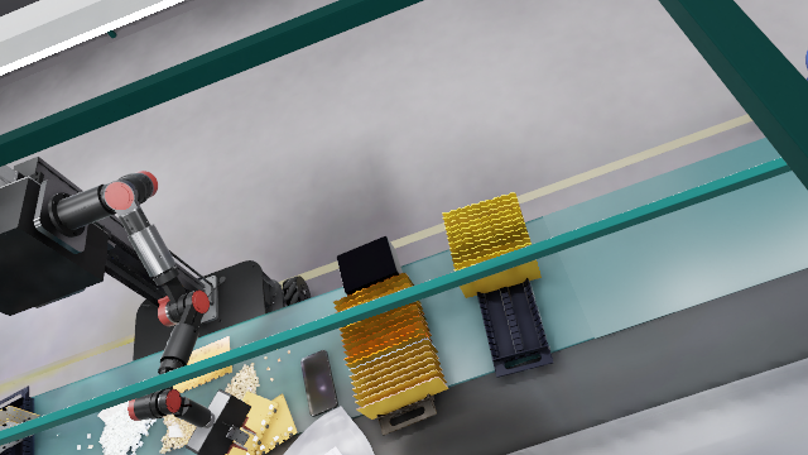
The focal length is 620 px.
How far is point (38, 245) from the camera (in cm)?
151.6
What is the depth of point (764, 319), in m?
1.405
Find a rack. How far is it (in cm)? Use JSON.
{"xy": [514, 336], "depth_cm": 151.8}
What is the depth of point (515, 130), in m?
2.874
